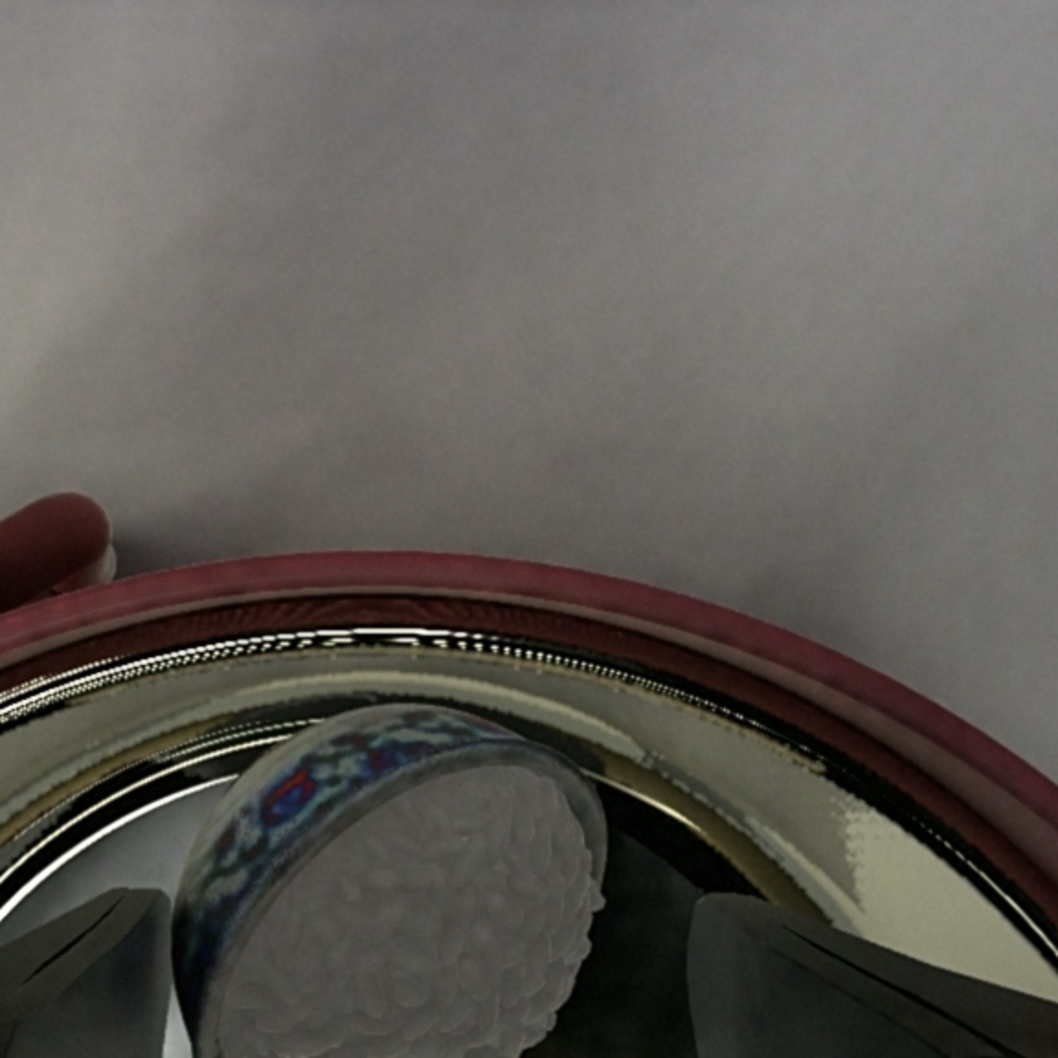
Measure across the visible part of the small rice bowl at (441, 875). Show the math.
True span: about 3.7 cm
Edge pixels: (180, 880), (602, 880)
Apparent span = 602 - 180 = 422 px
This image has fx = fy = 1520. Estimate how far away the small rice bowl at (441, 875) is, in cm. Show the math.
Distance from the camera = focal length * true span / apparent span = 1520 * 3.7 / 422 = 13.3 cm
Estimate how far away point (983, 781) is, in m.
0.10
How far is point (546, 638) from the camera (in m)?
0.11
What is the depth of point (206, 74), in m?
0.17
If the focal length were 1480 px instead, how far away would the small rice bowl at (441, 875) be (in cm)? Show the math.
Distance from the camera = focal length * true span / apparent span = 1480 * 3.7 / 422 = 13.0 cm
